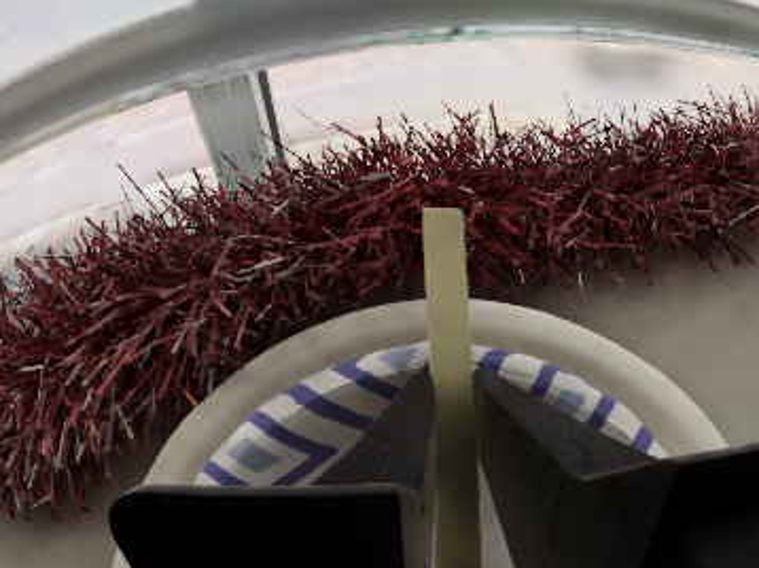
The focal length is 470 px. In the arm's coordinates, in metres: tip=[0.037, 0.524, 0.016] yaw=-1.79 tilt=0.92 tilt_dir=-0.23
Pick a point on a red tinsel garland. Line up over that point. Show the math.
Red tinsel garland: at (47, 416)
Spot straight below the gripper: (437, 444)
Error right in the image ≈ -0.128 m
Error up in the image ≈ 0.002 m
Image right, in the arm's axes = (cos(yaw), sin(yaw)) = (cos(-1.79), sin(-1.79)) = (-0.217, -0.976)
Image up, in the arm's axes = (-sin(yaw), cos(yaw)) = (0.976, -0.217)
Move = error right × image right + error up × image up = -0.128 × (-0.217, -0.976) + 0.002 × (0.976, -0.217) = (0.030, 0.124) m
New position = tip + move = (0.037, 0.524) + (0.030, 0.124) = (0.067, 0.648) m
Length of the move = √(0.030² + 0.124²) = 0.128 m
Already lined up (within 0.02 m)? 0.128 ≥ 0.02, so no
